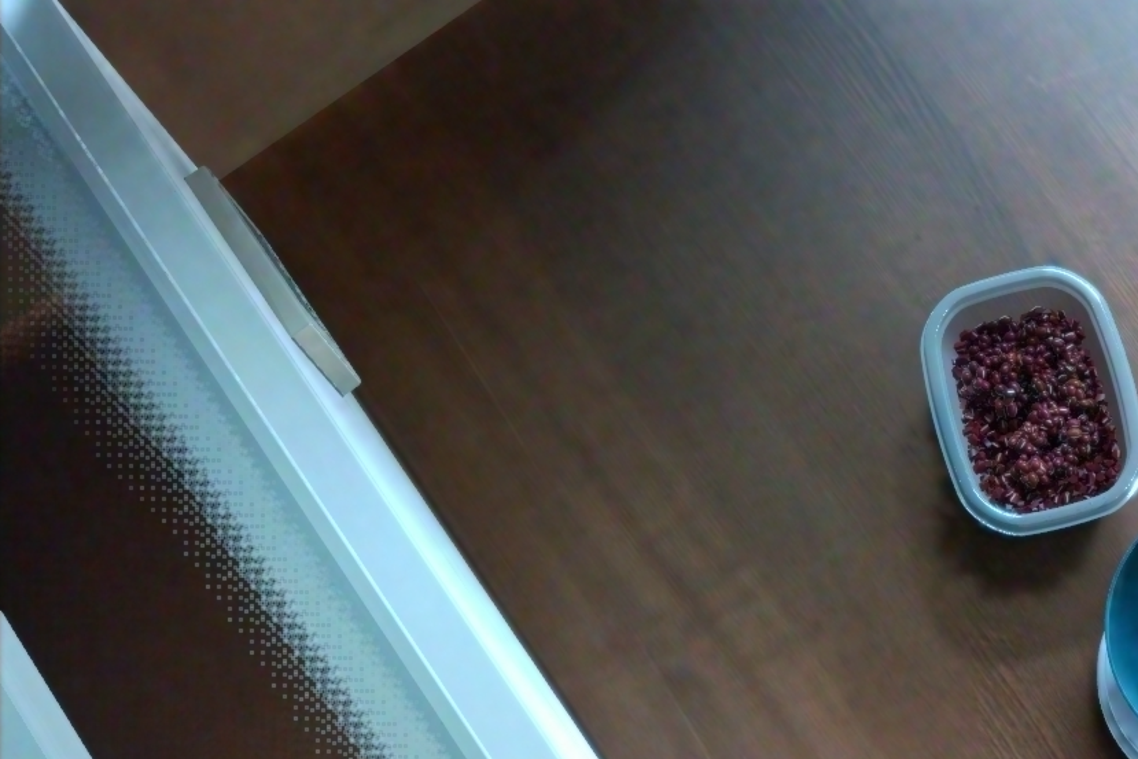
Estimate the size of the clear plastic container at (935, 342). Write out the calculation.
Physical span ≈ 16.2 cm
Opposite edges: (999, 275), (1067, 526)
Apparent span = sqrt((1067 - 999)^2 + (526 - 275)^2) = 260 px
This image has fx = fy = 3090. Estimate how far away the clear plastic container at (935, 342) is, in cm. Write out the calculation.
Distance from the camera = focal length * physical span / apparent span = 3090 * 16.2 / 260 = 192.5 cm
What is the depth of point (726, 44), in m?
2.043
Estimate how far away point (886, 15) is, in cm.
203.3
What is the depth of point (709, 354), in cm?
198.7
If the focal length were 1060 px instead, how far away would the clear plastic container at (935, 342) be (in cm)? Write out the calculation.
Distance from the camera = focal length * physical span / apparent span = 1060 * 16.2 / 260 = 66.0 cm
